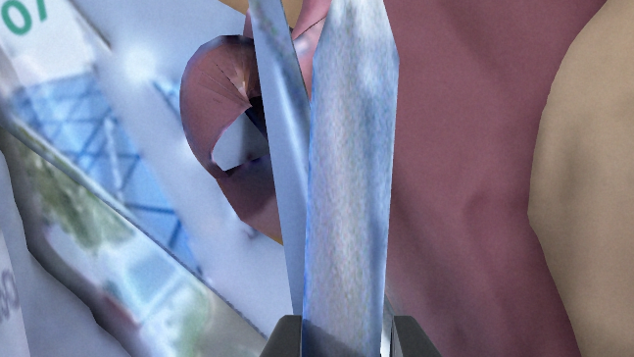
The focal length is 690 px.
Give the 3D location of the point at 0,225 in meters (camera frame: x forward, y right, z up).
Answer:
(0.232, -0.106, -0.016)

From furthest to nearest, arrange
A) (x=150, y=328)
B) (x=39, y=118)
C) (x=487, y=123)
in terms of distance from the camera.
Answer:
(x=39, y=118), (x=150, y=328), (x=487, y=123)

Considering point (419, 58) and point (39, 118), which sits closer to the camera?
point (419, 58)

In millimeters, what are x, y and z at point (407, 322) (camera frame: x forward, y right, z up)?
(101, 13, -21)

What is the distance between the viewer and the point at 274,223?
24.3 cm

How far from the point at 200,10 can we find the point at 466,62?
112 millimetres

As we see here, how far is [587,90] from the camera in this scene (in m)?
0.190

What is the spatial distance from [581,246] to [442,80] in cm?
6.4

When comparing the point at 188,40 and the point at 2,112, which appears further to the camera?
the point at 2,112

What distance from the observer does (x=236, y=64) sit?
0.761ft

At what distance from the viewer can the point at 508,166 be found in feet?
0.665

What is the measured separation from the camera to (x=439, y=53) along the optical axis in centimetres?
21.4

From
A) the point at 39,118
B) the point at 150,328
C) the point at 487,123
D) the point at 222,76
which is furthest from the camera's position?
the point at 39,118

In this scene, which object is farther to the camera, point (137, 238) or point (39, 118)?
point (39, 118)

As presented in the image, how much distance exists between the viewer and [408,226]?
211mm

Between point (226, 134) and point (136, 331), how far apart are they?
3.23 inches

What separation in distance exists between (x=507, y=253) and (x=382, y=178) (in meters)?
0.111

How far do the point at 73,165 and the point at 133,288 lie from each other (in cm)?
5.8

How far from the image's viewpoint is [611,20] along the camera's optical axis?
0.194 metres

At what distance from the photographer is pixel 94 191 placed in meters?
0.278

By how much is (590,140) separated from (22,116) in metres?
0.224

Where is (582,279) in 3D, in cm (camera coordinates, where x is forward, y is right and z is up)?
(18.4, 7.1, -2.7)

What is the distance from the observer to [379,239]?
0.101 m
